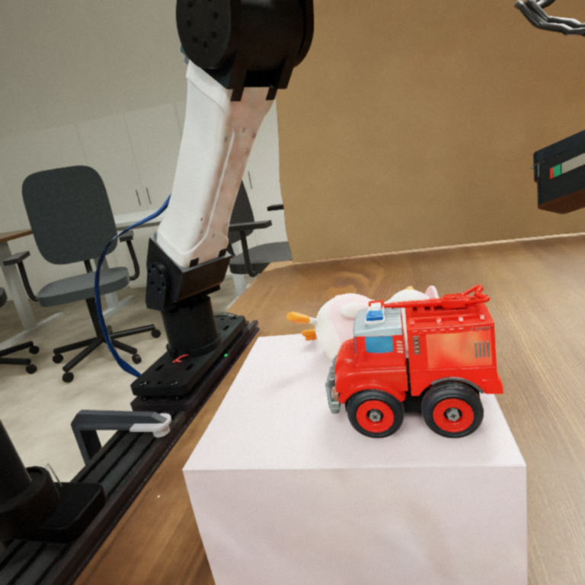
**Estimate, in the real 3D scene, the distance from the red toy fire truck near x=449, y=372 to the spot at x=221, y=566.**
The Euclidean distance from the red toy fire truck near x=449, y=372 to the spot at x=221, y=566 measures 0.189m.

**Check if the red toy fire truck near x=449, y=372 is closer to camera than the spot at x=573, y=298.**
Yes

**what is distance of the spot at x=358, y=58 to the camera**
The distance between the lens and the spot at x=358, y=58 is 0.900m.

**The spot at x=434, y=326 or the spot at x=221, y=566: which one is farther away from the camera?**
Of the pair the spot at x=434, y=326 and the spot at x=221, y=566, the one farther out is the spot at x=221, y=566.

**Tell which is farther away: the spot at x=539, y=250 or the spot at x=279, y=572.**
In this photo, of the spot at x=539, y=250 and the spot at x=279, y=572, the more distant one is the spot at x=539, y=250.

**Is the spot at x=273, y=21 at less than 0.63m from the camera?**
Yes

